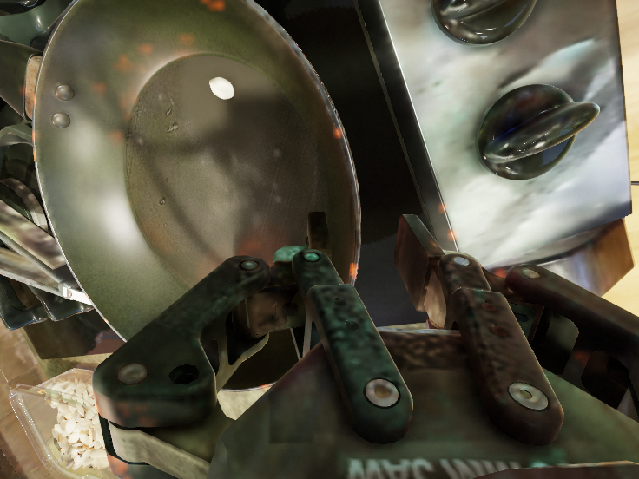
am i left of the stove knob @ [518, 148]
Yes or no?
Yes
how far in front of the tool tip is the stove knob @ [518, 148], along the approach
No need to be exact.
0.04 m from the fingertips.
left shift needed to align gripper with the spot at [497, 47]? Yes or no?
No
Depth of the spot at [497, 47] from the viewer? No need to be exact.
Estimated at 0.21 m.
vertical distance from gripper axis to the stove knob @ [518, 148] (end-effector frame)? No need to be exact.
It's 0.03 m up.
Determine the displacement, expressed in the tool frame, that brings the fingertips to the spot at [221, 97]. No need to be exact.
Move the gripper 0.06 m left, 0.05 m up and 0.06 m forward.
